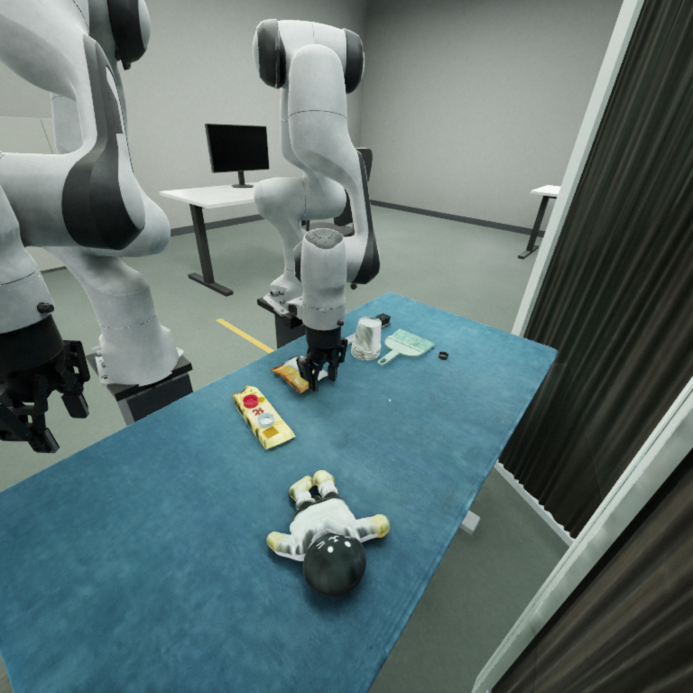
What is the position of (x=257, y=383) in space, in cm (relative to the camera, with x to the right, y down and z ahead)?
(-21.0, 8.9, 82.2)

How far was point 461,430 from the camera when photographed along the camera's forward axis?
28.34 inches

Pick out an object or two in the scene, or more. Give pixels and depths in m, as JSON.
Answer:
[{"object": "yellow snack bag", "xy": [272, 439], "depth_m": 0.658}]

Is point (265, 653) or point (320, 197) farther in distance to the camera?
point (320, 197)

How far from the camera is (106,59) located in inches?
16.72

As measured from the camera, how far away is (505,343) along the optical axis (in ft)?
3.38

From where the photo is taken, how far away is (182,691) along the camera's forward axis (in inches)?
14.78

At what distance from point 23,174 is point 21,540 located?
49.9 cm

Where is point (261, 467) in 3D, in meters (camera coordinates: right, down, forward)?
(-0.153, 0.217, 0.623)

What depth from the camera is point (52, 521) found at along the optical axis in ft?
1.73

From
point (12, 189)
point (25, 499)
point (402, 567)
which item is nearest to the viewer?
point (12, 189)

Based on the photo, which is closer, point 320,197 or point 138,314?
point 138,314

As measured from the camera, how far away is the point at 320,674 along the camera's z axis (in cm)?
39.2

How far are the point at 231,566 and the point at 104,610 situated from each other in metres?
0.15

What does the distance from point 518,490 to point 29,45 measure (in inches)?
63.84

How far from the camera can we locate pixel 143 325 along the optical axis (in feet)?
2.42

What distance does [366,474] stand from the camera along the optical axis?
0.62m

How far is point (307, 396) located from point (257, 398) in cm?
11.3
